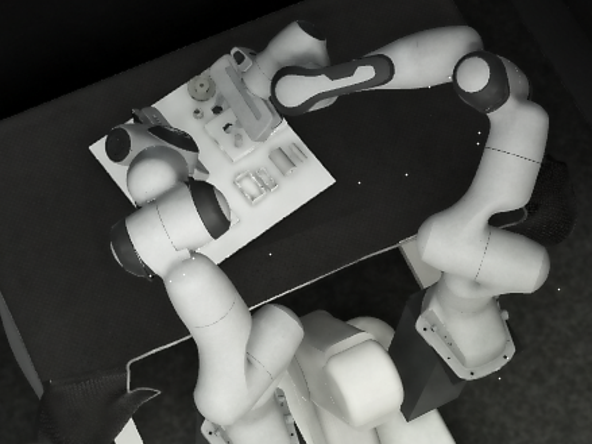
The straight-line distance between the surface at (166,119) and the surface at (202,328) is 2.7 feet.
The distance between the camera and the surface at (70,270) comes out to 11.0 feet.
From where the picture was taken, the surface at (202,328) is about 9.1 feet away.
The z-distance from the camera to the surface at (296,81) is 10.4 feet.
